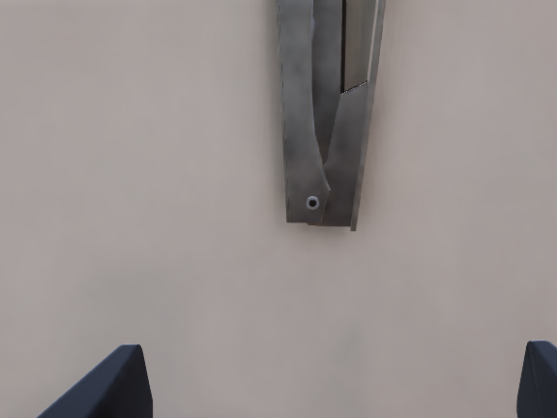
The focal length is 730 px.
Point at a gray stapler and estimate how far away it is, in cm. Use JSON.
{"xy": [309, 44], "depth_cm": 17.6}
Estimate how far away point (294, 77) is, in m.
0.18
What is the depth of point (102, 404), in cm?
8.8
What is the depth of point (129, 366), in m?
0.10
